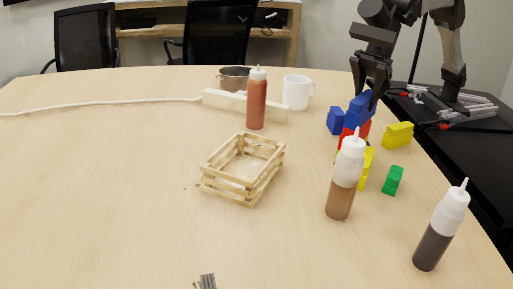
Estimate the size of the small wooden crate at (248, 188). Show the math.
Real size ≈ 13.6 cm
Opposite edges: (210, 155), (274, 178)
Size in the image = √((274 - 210)² + (178 - 155)²) = 68 px
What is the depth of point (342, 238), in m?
0.554
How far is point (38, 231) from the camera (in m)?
0.492
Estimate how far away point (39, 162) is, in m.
0.656
